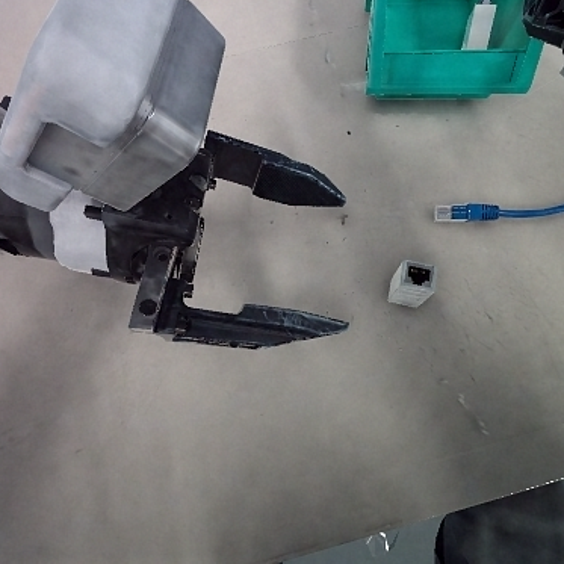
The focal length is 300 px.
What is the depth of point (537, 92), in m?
0.26
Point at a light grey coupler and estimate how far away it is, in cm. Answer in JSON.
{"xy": [409, 289], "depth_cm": 17.2}
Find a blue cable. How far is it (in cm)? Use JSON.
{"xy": [483, 212], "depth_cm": 21.0}
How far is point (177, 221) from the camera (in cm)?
10.3
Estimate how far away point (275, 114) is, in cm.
26.9
